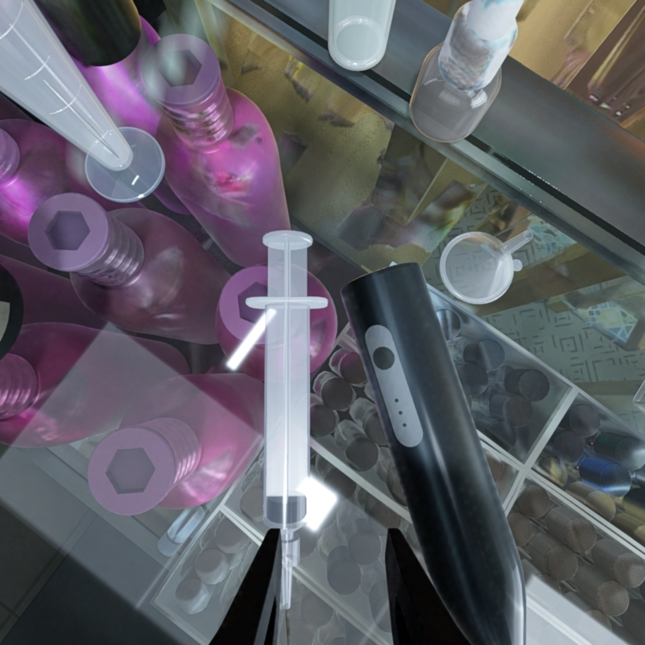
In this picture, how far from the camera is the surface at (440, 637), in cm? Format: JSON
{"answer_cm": 7.2}
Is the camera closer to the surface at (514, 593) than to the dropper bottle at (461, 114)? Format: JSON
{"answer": true}
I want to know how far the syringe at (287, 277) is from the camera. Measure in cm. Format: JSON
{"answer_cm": 13.7}
